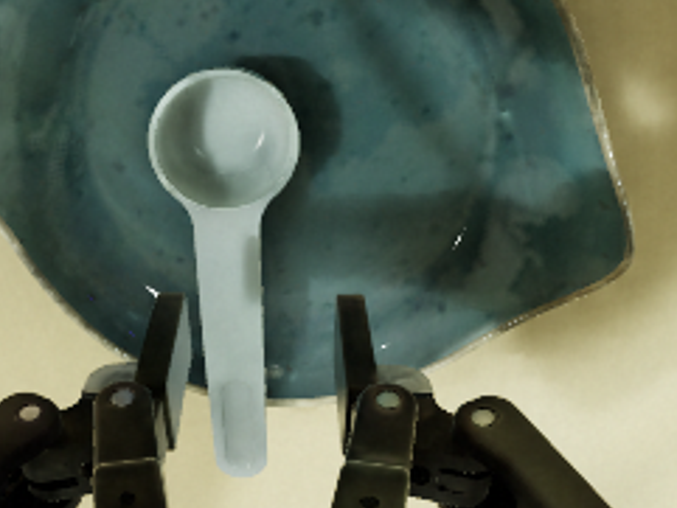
Q1. For the log: distance between the white spoon at pixel column 220, row 147 and the spot at column 18, row 461?
A1. Around 119 millimeters

Q2. Which is further off, the spot at column 18, row 461 or the spot at column 338, row 197?
A2. The spot at column 338, row 197

Q3. I'm trying to tell which is farther from the camera, the white spoon at pixel column 220, row 147 or the spot at column 287, row 335.
A3. The spot at column 287, row 335

Q4. Is the spot at column 310, row 23 less than 300 millimeters from the camera? (Y/N)
A4. Y

Q5. How far apart are the spot at column 310, row 23 and the spot at column 119, row 169 in real space, point to point?
A5. Around 77 millimeters

Q6. How much further from the lens than the spot at column 330, row 138 is the spot at column 546, row 338?
A6. Around 64 millimeters

Q7. Depth reading at the spot at column 119, row 169?
A7. Around 205 millimeters

